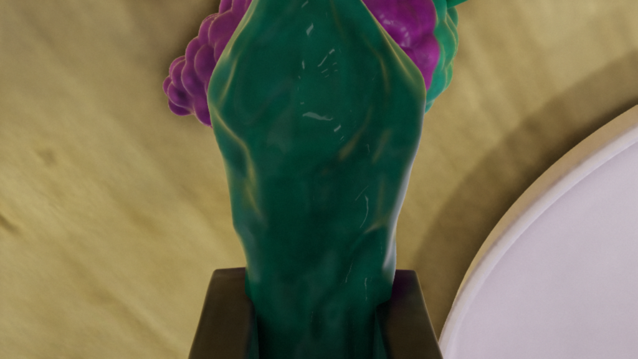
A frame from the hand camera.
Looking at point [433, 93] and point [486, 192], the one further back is point [486, 192].
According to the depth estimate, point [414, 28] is 145 millimeters from the camera.
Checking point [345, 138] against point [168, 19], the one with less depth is point [345, 138].
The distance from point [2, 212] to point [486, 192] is 153 millimeters.
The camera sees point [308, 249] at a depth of 85 millimeters.
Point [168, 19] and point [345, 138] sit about 130 millimeters from each other.
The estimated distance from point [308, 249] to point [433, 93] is 78 millimeters.
